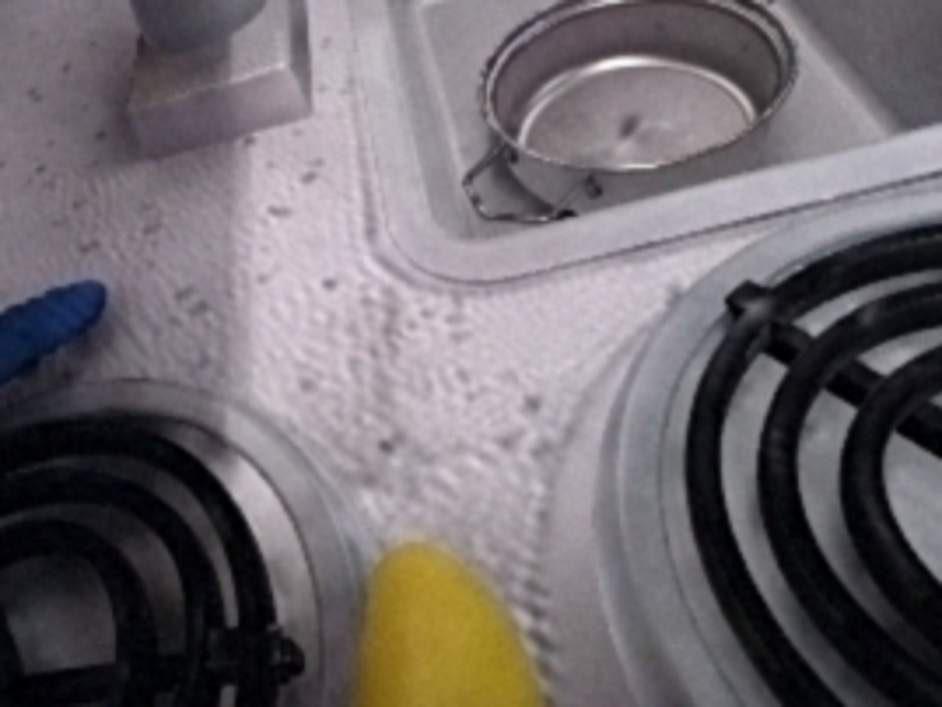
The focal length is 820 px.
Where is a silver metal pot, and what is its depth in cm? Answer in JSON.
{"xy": [593, 124], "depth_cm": 30.0}
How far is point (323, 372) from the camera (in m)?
0.179
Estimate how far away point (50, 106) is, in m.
0.283
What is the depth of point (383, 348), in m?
0.179
